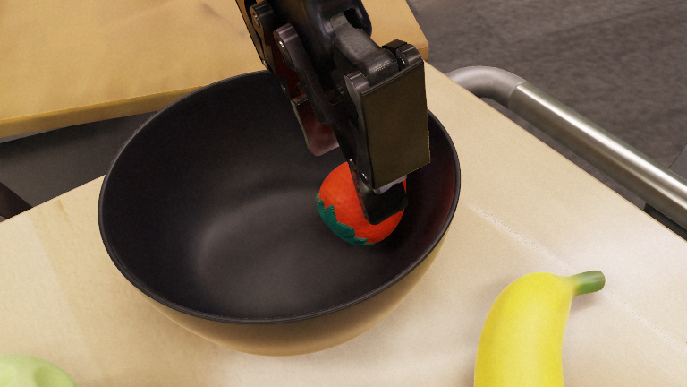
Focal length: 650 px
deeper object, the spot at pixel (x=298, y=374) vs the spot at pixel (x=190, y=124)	spot at pixel (x=190, y=124)
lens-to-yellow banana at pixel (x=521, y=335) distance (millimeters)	271
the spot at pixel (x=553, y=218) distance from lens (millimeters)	363
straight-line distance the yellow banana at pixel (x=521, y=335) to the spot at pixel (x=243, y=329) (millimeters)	115
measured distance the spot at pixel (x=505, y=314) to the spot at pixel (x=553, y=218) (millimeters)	103
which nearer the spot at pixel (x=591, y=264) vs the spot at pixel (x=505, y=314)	spot at pixel (x=505, y=314)
